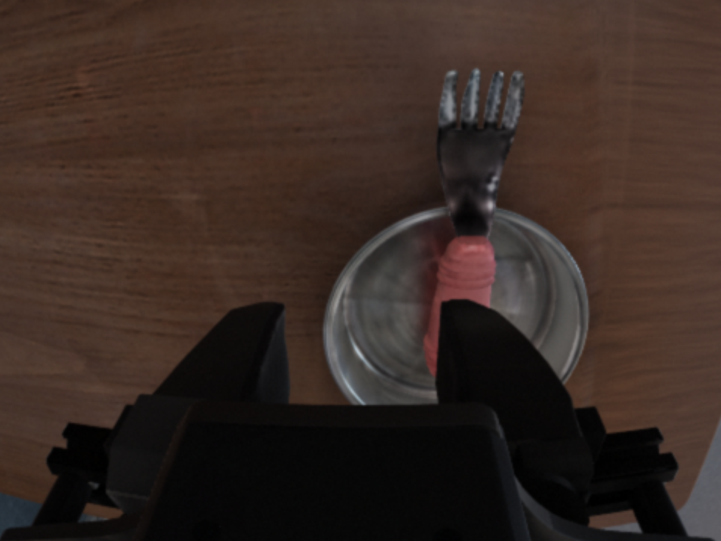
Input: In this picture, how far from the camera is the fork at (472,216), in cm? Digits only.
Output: 17.3
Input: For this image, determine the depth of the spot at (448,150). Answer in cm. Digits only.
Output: 16.6
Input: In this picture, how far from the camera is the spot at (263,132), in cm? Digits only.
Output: 19.6
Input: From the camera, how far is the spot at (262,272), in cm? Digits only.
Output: 21.7
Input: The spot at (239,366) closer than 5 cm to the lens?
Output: No.
